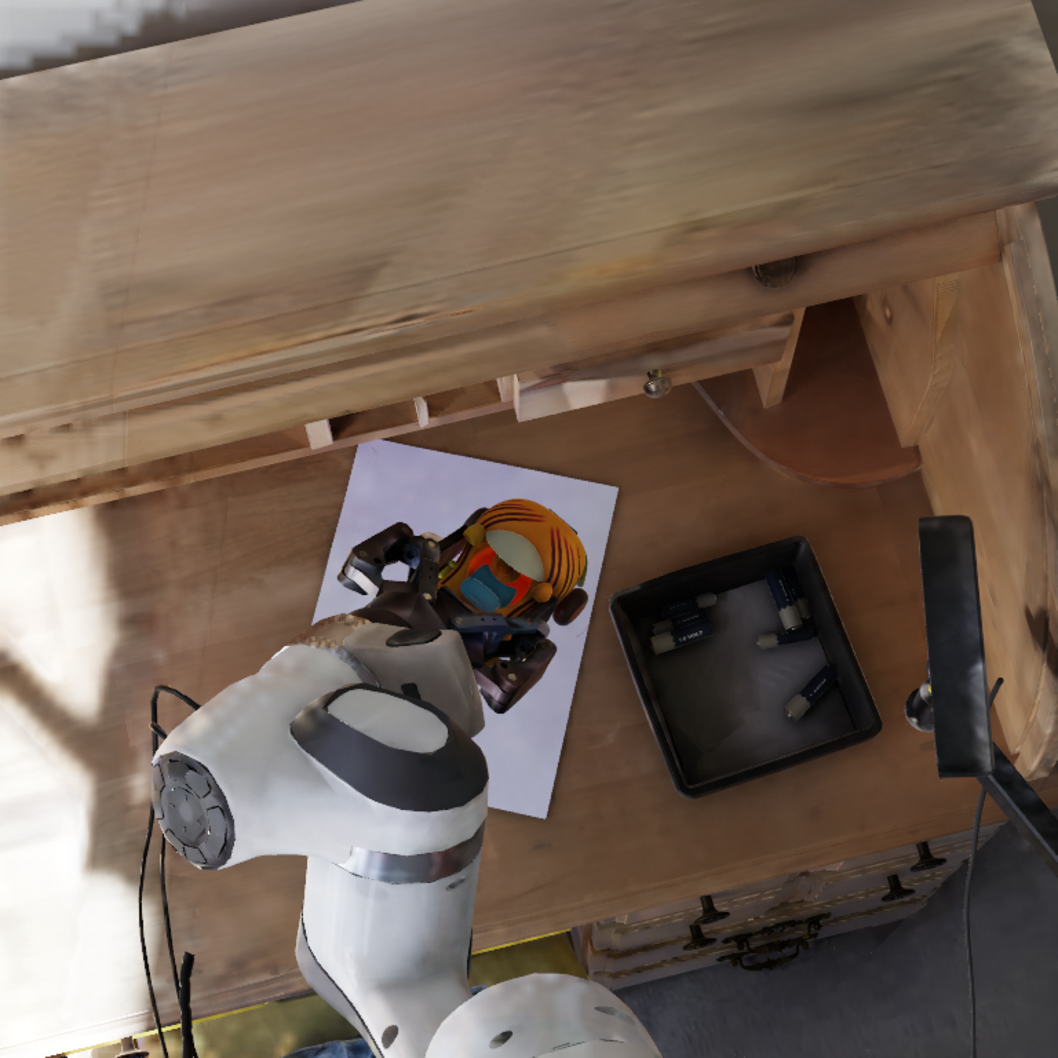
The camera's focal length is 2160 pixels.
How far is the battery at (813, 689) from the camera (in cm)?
172.8
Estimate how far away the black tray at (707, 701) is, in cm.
167.8
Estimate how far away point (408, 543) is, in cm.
140.7
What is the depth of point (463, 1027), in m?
0.987
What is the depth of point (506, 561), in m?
1.416
